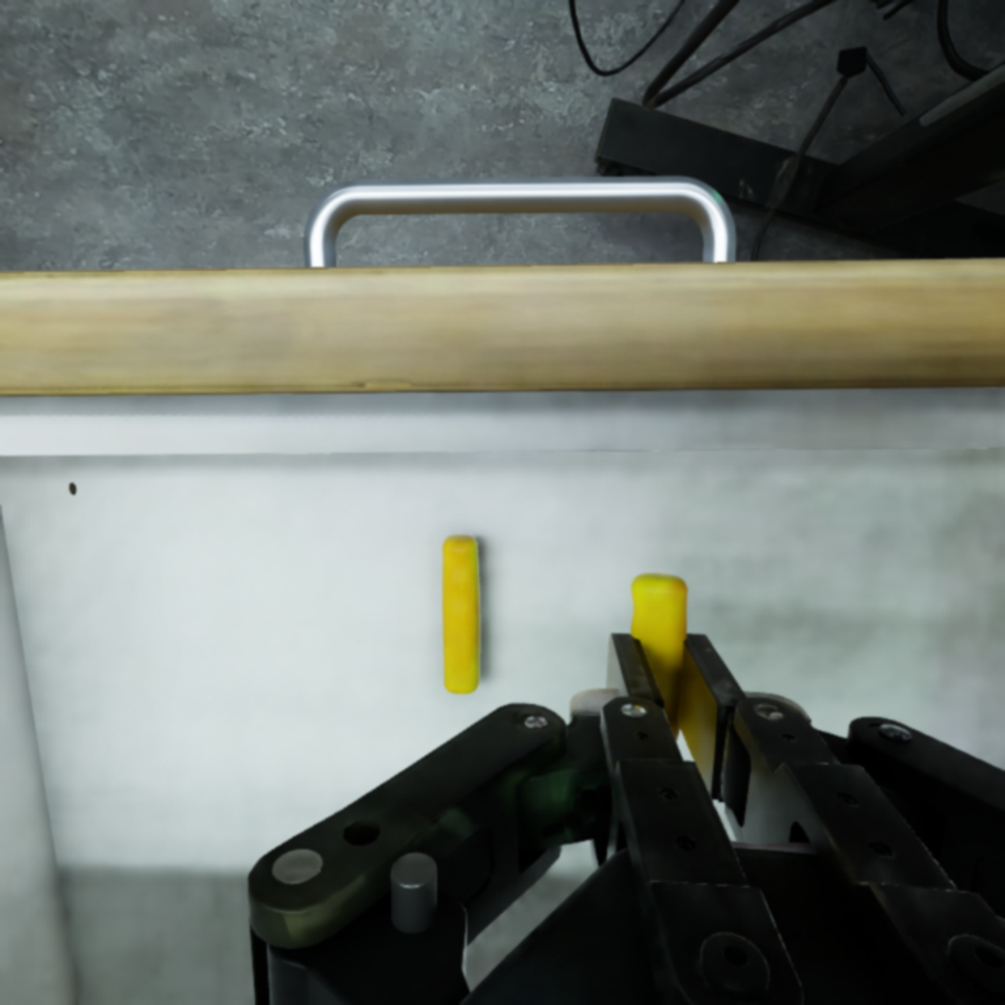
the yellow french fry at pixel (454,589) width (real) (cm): 1.3
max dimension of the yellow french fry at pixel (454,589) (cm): 5.6
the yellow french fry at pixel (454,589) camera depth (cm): 21.8
